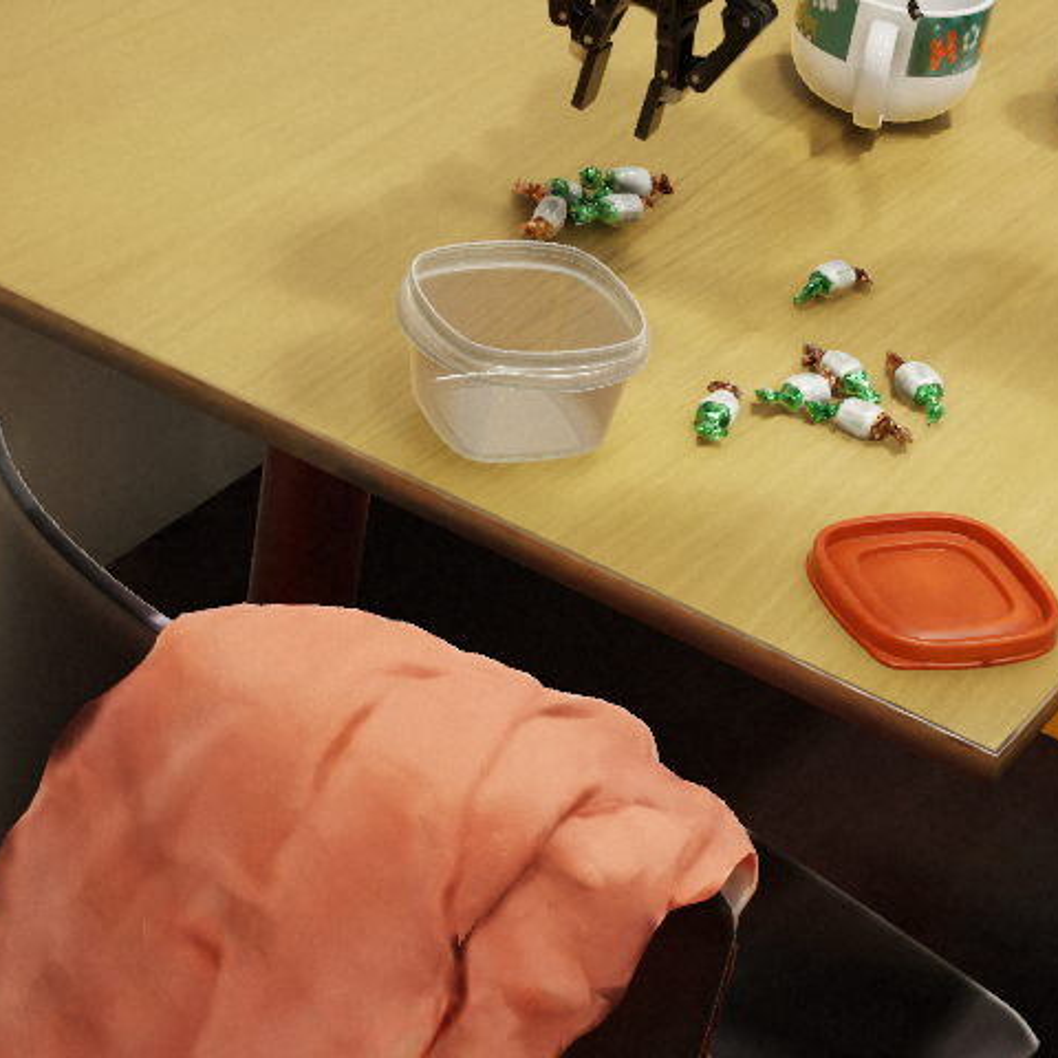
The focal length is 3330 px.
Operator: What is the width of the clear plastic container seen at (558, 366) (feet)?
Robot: 0.4
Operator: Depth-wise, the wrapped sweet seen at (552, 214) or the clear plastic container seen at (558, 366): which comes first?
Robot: clear plastic container
